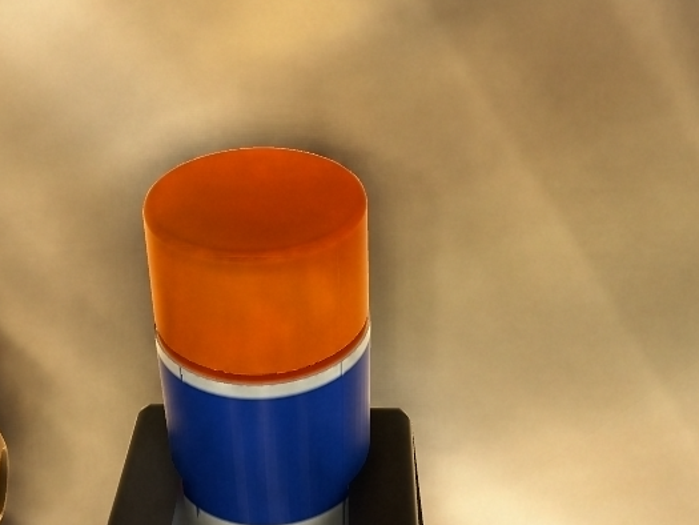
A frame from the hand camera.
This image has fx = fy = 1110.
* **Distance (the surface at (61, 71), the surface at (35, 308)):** 1 in
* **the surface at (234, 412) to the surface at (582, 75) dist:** 2 in
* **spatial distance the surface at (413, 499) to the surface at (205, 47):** 2 in
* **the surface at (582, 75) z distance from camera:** 4 in
